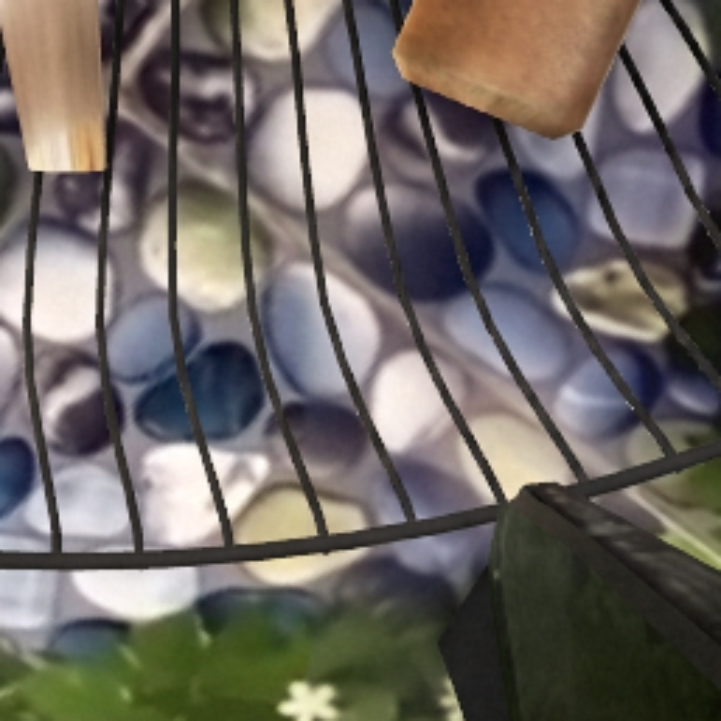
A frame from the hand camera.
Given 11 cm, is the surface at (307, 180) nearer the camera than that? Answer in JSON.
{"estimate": false}
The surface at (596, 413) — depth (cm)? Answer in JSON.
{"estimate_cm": 57.4}
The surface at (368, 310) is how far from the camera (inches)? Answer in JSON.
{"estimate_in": 21.4}
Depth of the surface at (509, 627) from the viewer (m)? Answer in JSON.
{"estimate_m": 0.128}
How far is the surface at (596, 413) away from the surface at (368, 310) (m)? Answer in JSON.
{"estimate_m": 0.097}
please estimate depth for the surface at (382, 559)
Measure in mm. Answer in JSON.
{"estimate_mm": 586}
